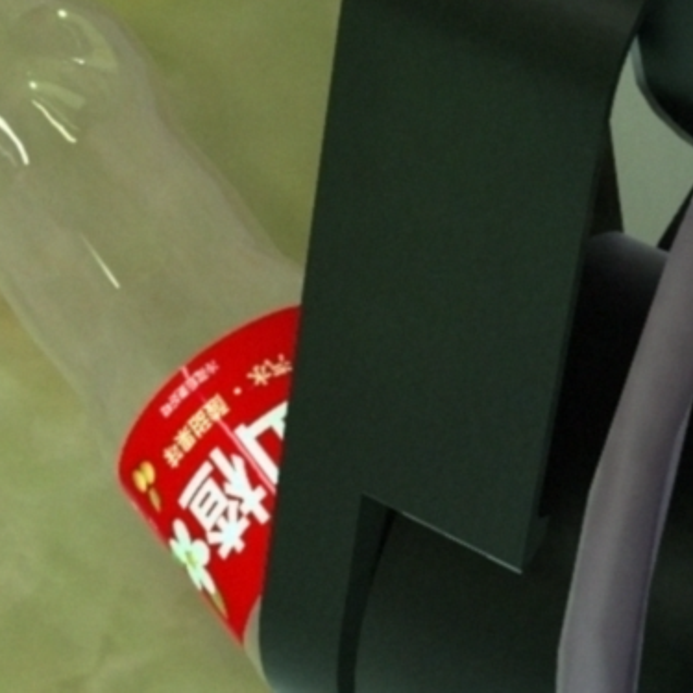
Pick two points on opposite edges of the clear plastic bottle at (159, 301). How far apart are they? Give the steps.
True span ≈ 5.1 cm
Opposite edges: (61, 374), (262, 227)
Span in the image = √((262 - 61)² + (374 - 227)²) = 249 px
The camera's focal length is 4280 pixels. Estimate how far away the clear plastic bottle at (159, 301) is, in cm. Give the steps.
Depth = focal length × true span / span in the image = 4280 × 5.1 / 249 = 87.7 cm
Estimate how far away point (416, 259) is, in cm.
41.2
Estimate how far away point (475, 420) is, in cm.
41.8
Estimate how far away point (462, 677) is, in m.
0.438
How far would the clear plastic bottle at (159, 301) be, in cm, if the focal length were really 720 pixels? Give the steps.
Depth = focal length × true span / span in the image = 720 × 5.1 / 249 = 14.7 cm
